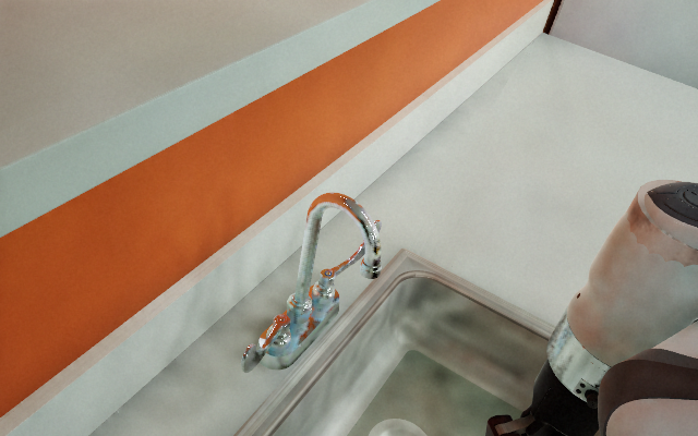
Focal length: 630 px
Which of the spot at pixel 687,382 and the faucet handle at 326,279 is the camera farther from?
the faucet handle at 326,279
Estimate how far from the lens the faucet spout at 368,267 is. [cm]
67.6 cm
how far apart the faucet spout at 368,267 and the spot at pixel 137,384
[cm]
29.7 cm
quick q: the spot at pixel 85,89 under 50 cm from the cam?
yes
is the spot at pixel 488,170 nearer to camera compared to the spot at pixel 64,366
no
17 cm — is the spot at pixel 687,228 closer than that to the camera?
no
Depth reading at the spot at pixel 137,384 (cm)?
71.6 cm
